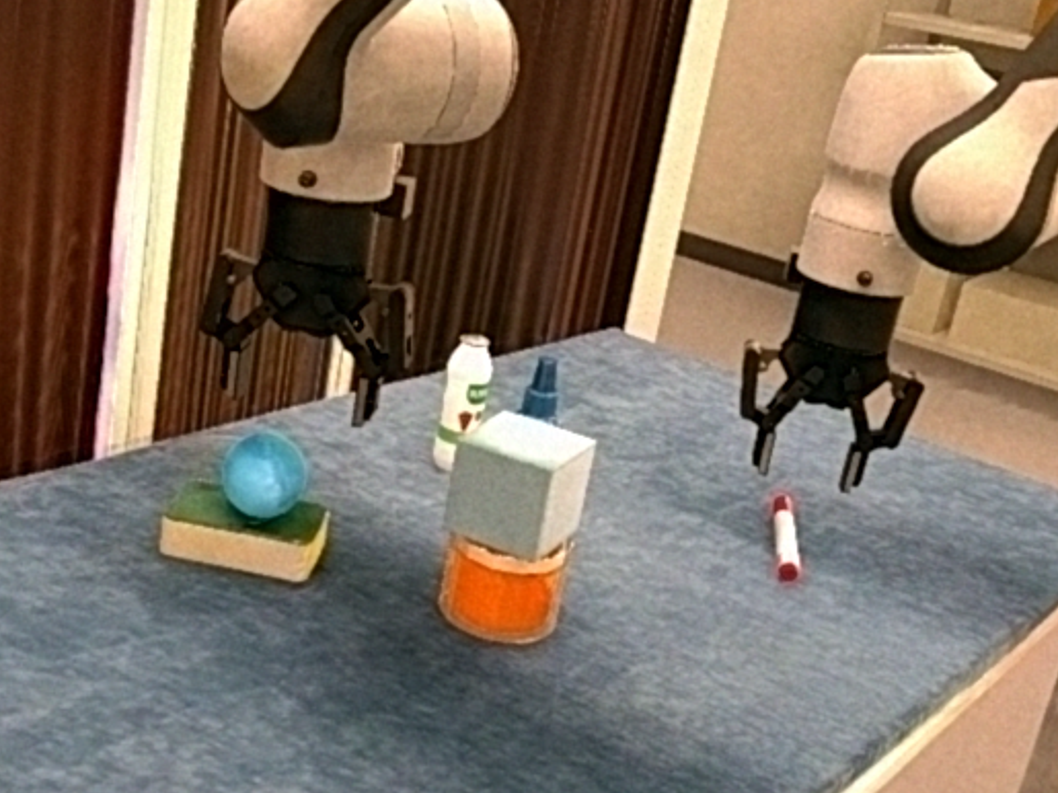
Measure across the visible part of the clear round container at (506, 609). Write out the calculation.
Actual size ≈ 8.1 cm
Opposite edges: (441, 588), (558, 609)
Size in the image = sqrt((558 - 441)^2 + (609 - 588)^2) = 119 px
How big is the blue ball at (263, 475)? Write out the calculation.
Actual size ≈ 6.0 cm
Opposite edges: (263, 433), (263, 517)
Size in the image = 517 - 433 = 84 px
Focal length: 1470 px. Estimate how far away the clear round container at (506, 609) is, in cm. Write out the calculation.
Depth = focal length * actual size / size in the image = 1470 * 8.1 / 119 = 100.1 cm
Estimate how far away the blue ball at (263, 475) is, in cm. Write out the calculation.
Depth = focal length * actual size / size in the image = 1470 * 6.0 / 84 = 105.0 cm
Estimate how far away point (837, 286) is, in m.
1.08
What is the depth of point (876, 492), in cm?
134.9
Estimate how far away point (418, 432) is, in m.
1.34
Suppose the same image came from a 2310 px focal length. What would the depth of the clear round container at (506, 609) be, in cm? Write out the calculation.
Depth = focal length * actual size / size in the image = 2310 * 8.1 / 119 = 157.2 cm
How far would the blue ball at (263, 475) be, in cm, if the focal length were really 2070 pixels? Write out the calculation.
Depth = focal length * actual size / size in the image = 2070 * 6.0 / 84 = 147.9 cm
